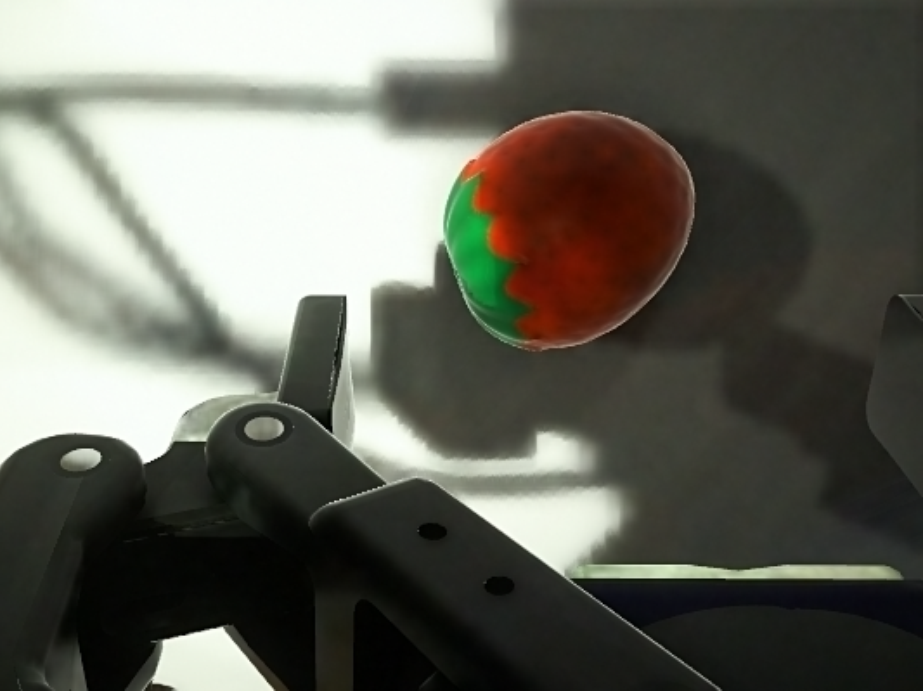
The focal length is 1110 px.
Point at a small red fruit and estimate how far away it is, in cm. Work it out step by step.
Position in the image: (579, 226)
Edge pixels: (457, 277), (689, 170)
Apparent size = √((689 - 457)² + (277 - 170)²) = 255 px
True size ≈ 4.6 cm
Depth = focal length × true size / apparent size = 1110 × 4.6 / 255 = 20.0 cm
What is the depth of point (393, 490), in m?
0.098
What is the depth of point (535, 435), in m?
0.258
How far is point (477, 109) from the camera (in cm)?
22.6
